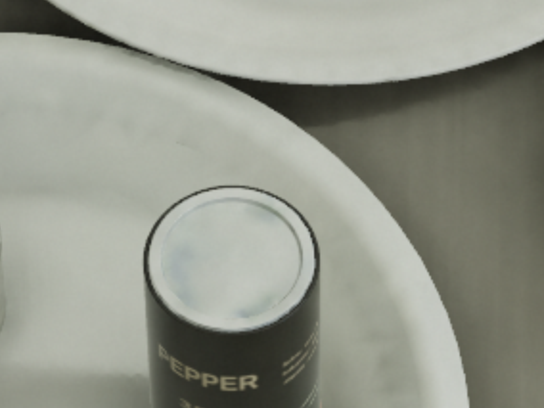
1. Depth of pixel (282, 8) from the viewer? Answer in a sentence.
As far as I can tell, pixel (282, 8) is 4.7ft from the camera.
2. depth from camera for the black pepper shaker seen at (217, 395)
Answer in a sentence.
The black pepper shaker seen at (217, 395) appears at a camera distance of 4.3ft.
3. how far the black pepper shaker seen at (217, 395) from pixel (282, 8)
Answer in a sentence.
The actual distance between the black pepper shaker seen at (217, 395) and pixel (282, 8) is close to 0.5ft.
